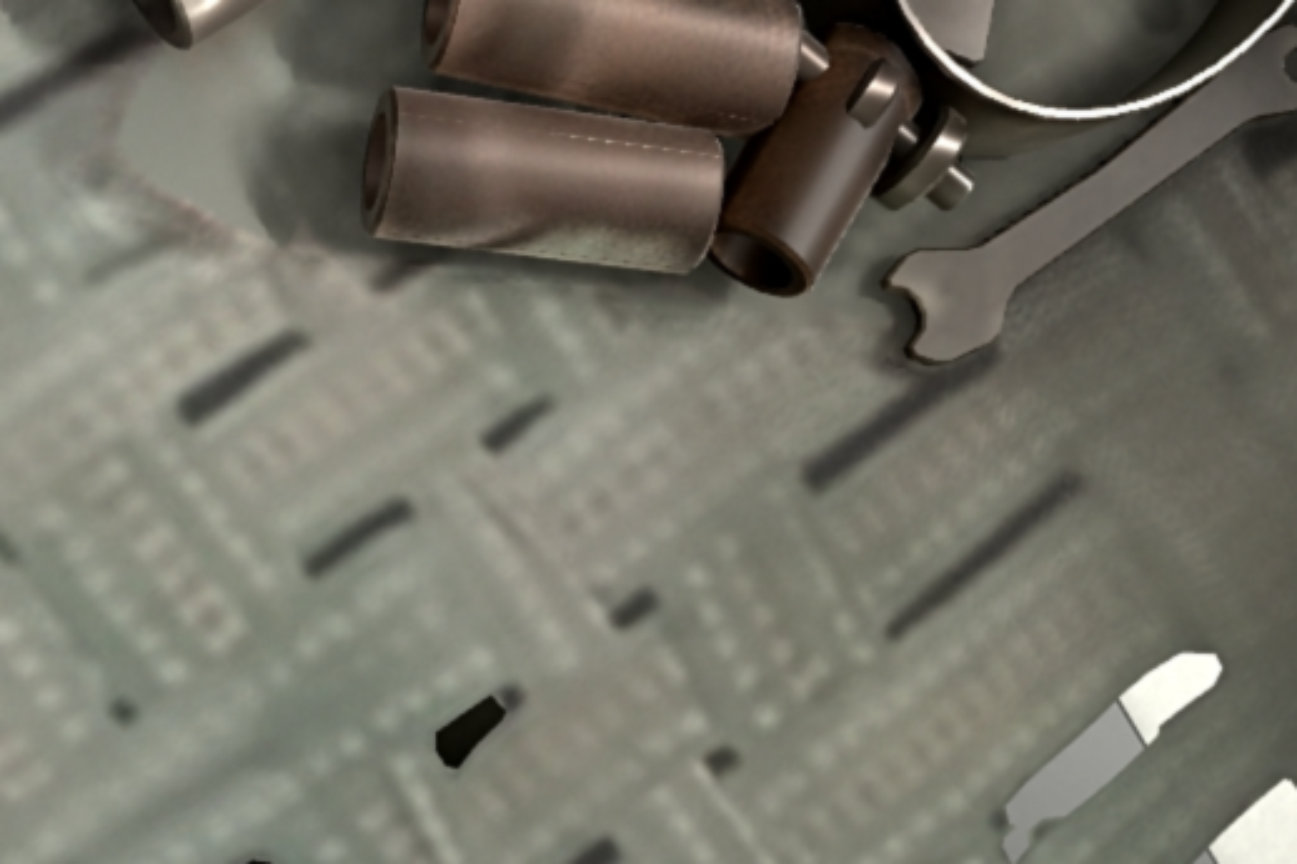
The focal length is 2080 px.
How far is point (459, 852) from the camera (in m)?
0.40
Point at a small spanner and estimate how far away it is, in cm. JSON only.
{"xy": [975, 304], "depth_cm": 42.3}
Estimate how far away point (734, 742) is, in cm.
41.2
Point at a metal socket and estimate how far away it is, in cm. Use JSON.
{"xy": [529, 171], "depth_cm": 37.9}
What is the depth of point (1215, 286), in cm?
43.8
